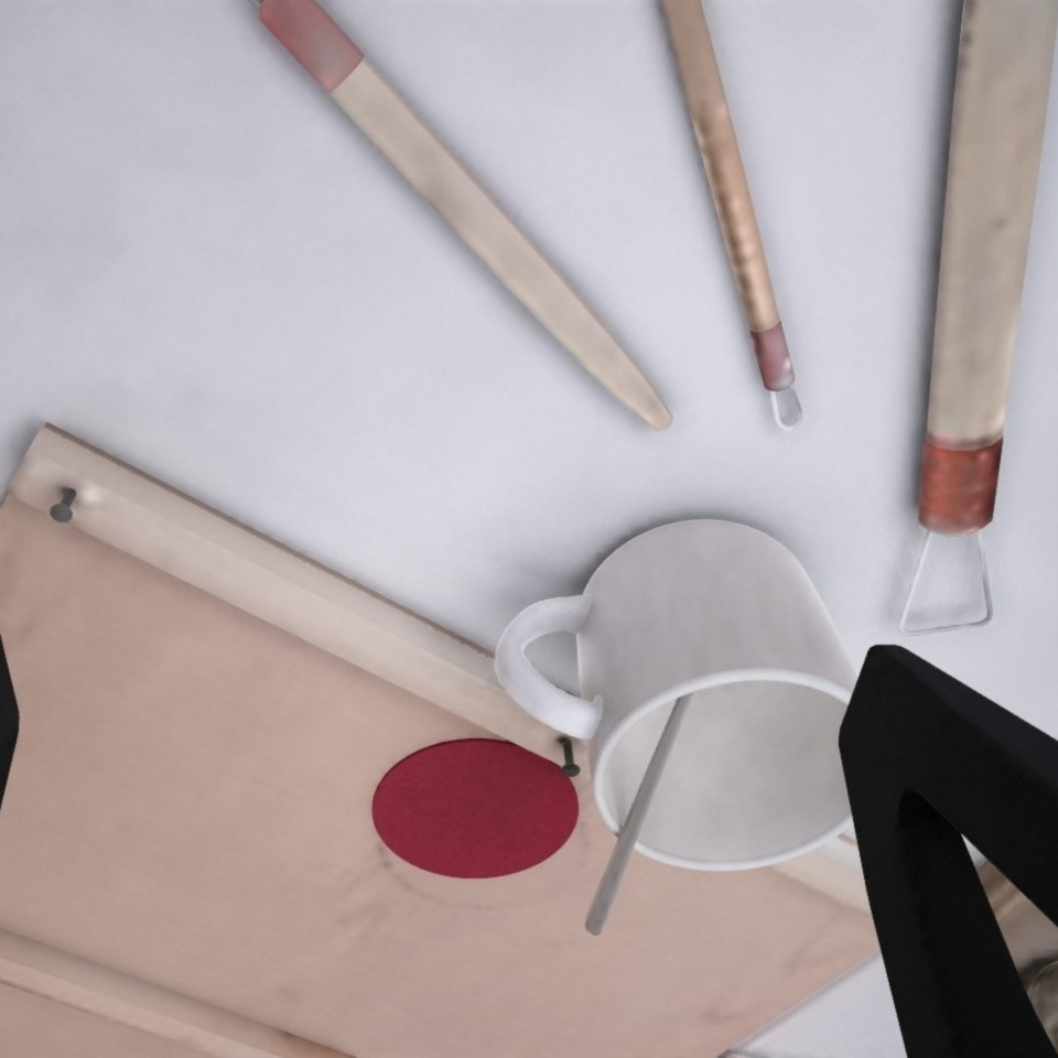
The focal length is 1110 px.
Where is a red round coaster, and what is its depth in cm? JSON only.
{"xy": [510, 830], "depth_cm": 48.8}
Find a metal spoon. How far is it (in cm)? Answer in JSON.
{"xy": [617, 864], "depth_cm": 35.6}
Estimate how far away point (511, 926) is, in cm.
53.1
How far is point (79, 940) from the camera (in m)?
0.543
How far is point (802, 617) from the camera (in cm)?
34.9
